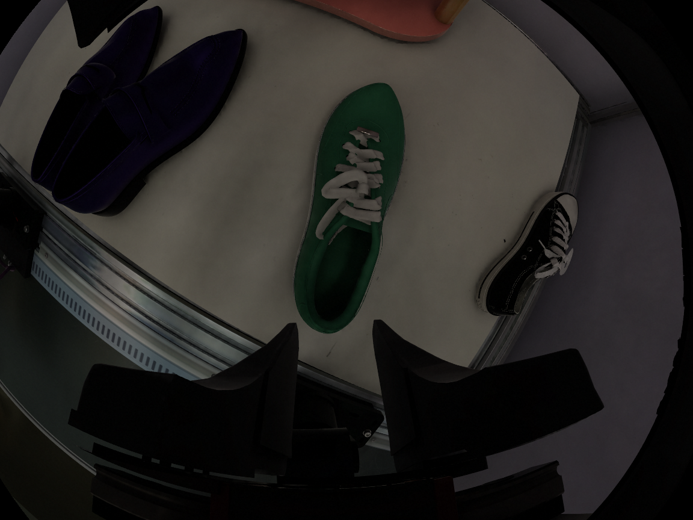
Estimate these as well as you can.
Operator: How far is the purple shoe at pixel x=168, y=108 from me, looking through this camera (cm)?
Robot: About 22.5 centimeters from the camera.
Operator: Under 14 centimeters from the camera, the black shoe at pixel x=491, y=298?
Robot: no
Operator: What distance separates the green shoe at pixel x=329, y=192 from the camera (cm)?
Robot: The camera is 21.9 centimeters from the green shoe at pixel x=329, y=192.
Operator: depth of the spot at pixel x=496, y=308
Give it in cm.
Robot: 31.9 centimeters or so.
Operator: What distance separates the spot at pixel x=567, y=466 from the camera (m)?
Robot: The camera is 0.213 meters from the spot at pixel x=567, y=466.
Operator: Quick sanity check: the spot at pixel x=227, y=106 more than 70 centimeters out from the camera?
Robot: no
